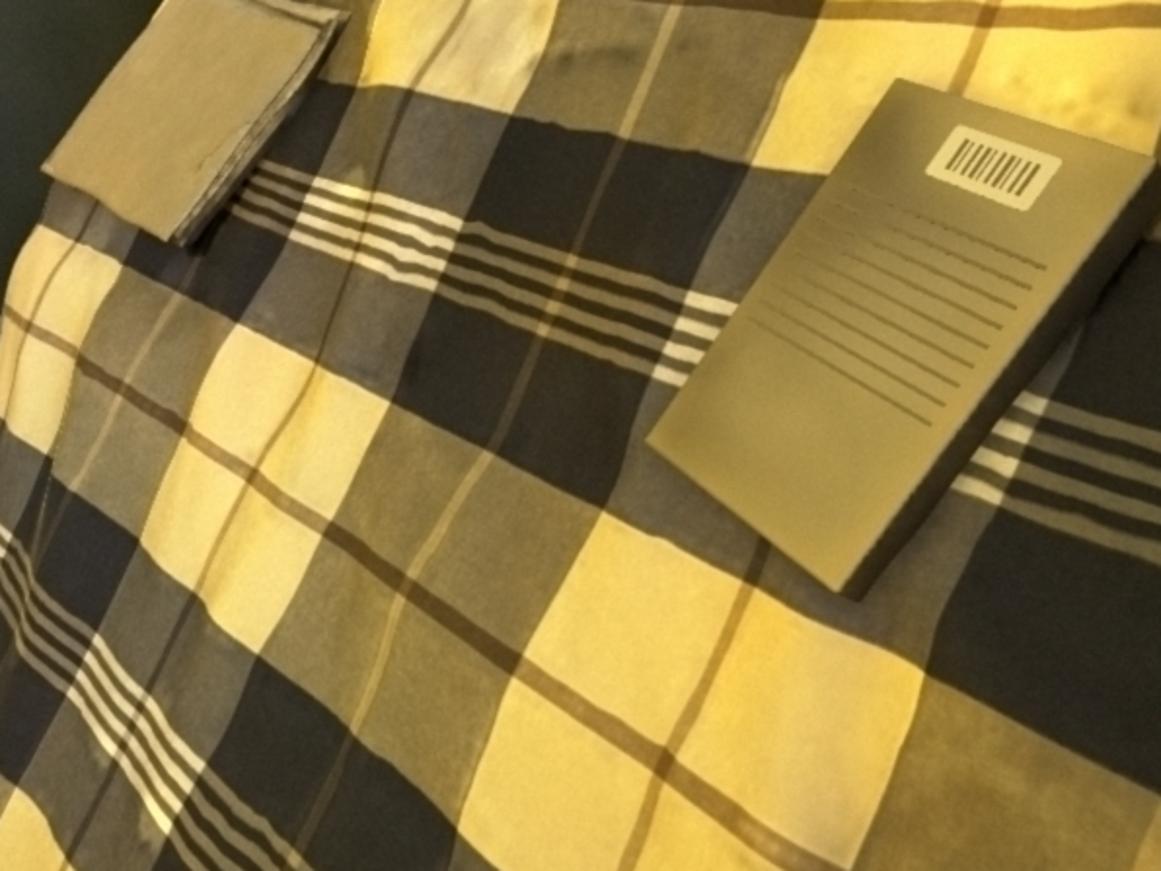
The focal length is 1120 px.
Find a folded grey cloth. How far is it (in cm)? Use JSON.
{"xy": [240, 92], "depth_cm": 73.5}
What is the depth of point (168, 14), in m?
0.83
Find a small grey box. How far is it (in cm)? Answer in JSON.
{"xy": [801, 392], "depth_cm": 41.0}
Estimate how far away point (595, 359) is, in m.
0.51
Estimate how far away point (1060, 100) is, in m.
0.40
